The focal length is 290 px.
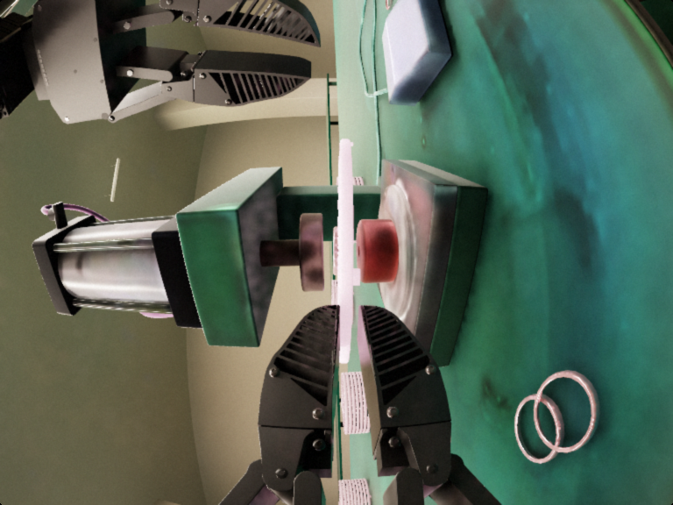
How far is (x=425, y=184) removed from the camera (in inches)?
5.62

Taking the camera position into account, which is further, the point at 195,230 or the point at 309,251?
the point at 309,251

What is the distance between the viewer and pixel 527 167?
0.333ft

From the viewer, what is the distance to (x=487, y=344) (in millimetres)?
137

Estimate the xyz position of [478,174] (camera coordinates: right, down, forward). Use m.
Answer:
(0.079, -0.044, 0.144)

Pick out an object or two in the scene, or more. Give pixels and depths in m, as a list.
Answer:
- pinkish ring (534,396): 0.089 m
- press machine (232,273): 0.167 m
- cord (379,166): 0.392 m
- grille (346,416): 0.500 m
- angular box (417,20): 0.146 m

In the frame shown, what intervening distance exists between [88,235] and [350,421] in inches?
20.73

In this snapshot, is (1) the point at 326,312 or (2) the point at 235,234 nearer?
(1) the point at 326,312

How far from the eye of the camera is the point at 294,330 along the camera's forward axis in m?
0.107

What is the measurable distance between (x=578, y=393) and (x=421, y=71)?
20.2 cm

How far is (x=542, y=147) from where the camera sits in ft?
0.293

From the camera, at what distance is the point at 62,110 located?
0.323 feet

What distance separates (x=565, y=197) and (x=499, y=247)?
0.051m

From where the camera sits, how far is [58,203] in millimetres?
179

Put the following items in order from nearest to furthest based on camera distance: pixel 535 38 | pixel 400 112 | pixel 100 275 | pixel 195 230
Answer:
1. pixel 535 38
2. pixel 195 230
3. pixel 100 275
4. pixel 400 112

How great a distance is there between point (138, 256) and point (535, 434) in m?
0.259

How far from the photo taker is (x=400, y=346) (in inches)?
3.95

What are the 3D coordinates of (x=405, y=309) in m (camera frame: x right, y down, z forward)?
(0.045, 0.037, 0.182)
